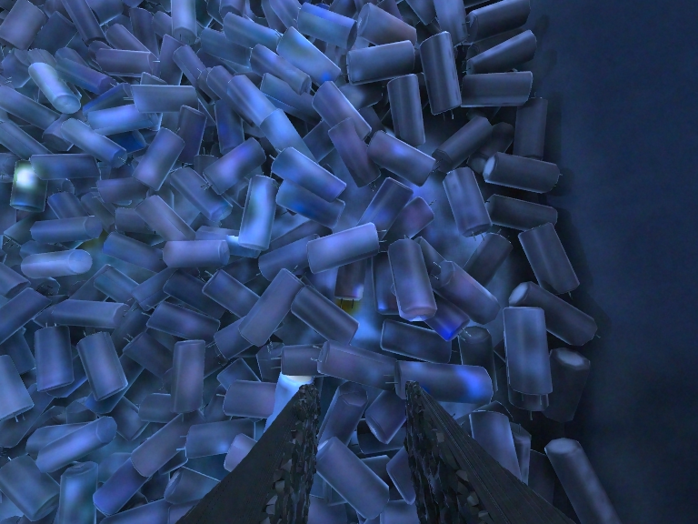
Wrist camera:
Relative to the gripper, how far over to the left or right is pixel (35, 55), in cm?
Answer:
19.0 centimetres left
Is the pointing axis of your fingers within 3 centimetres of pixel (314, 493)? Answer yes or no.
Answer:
No
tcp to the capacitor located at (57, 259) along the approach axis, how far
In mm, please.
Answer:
66 millimetres
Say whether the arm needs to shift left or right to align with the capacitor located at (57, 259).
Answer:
Left
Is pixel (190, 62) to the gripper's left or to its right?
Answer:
Left
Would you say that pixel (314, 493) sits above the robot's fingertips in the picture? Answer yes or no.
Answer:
No
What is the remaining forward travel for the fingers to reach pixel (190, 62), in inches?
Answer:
4.7 inches
